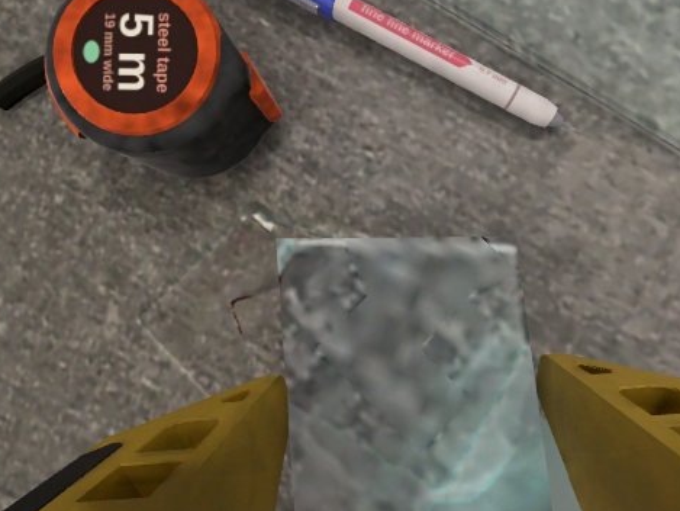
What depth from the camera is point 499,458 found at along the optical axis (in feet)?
0.27

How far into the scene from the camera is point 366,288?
0.09m

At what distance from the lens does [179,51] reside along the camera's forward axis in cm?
11.4

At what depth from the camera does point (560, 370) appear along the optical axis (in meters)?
0.07

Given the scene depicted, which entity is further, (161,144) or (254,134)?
(254,134)

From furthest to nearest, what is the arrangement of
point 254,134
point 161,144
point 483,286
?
point 254,134
point 161,144
point 483,286

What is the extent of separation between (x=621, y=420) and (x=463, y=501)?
52 mm

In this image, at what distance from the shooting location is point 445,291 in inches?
3.49

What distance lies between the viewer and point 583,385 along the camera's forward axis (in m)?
0.06

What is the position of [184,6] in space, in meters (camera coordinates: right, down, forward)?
(-0.046, -0.076, 0.113)

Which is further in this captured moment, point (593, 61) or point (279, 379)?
point (593, 61)

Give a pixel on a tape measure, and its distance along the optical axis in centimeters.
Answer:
(181, 105), 11.2 centimeters

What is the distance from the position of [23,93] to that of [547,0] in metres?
0.21

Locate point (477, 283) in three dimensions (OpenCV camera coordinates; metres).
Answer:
(0.039, 0.008, 0.087)

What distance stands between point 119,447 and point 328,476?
51 millimetres

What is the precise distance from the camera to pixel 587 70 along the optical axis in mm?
122

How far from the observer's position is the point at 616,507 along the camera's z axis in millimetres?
55

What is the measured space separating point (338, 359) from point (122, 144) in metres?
0.09
